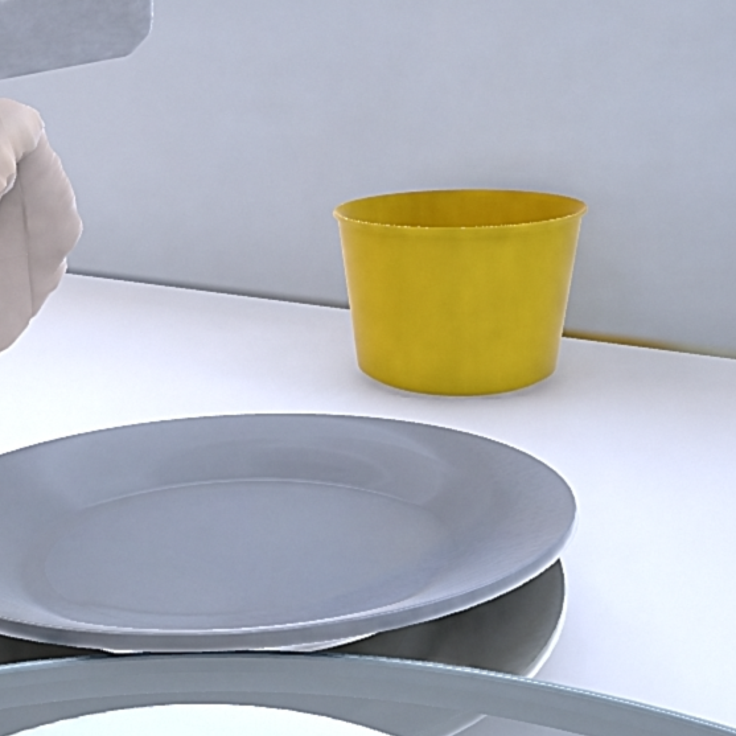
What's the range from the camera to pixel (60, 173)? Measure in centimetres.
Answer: 43 centimetres
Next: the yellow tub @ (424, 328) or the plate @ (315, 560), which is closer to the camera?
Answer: the plate
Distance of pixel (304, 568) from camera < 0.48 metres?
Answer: yes
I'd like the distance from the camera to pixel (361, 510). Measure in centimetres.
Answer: 37 centimetres
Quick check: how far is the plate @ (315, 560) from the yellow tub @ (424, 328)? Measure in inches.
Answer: 9 inches
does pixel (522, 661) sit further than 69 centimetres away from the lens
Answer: no
